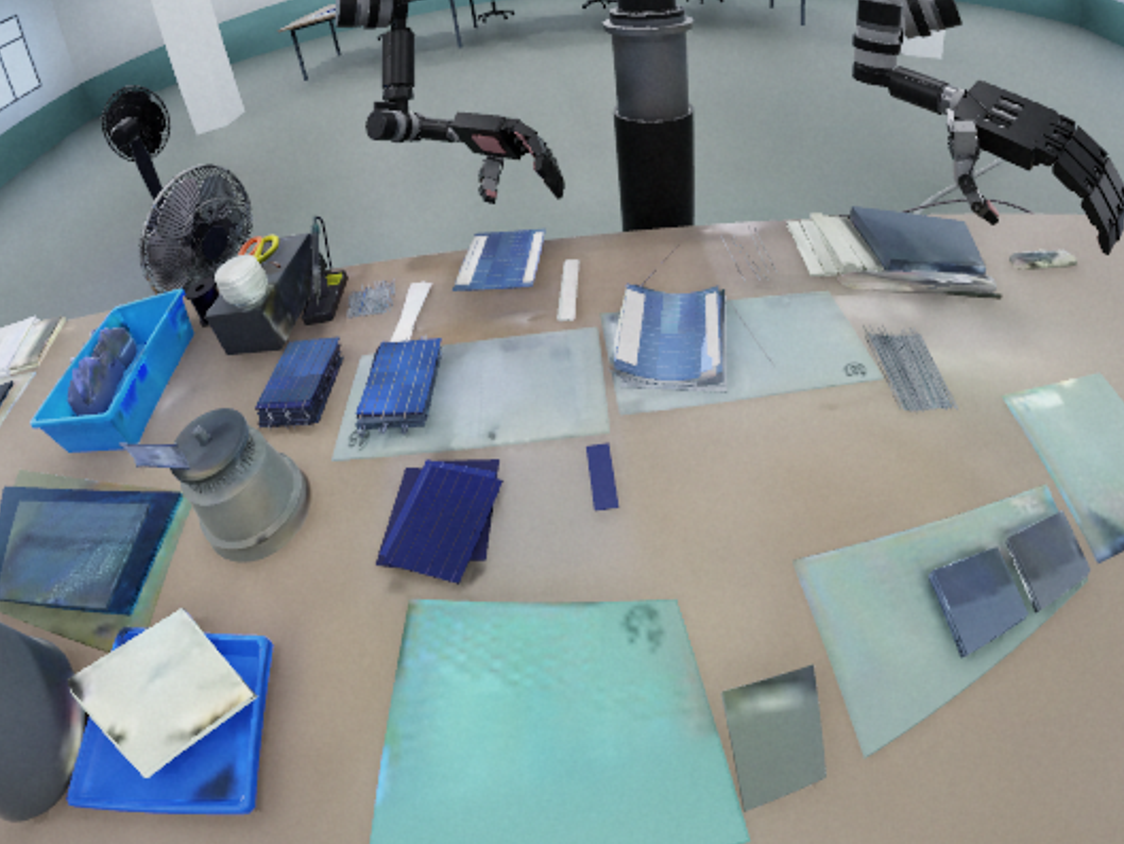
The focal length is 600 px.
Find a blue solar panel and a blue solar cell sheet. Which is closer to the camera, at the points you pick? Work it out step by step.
Blue solar panel: pixel (494, 258), depth ≈ 117.9 cm
Blue solar cell sheet: pixel (415, 364), depth ≈ 90.9 cm
Compare the depths: 90.9 < 117.9
Answer: blue solar cell sheet
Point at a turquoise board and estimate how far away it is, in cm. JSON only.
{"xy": [481, 683], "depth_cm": 56.8}
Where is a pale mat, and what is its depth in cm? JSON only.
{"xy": [812, 332], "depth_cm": 91.3}
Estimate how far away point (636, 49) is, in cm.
102.0
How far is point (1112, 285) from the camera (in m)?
0.914
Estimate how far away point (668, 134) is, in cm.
112.2
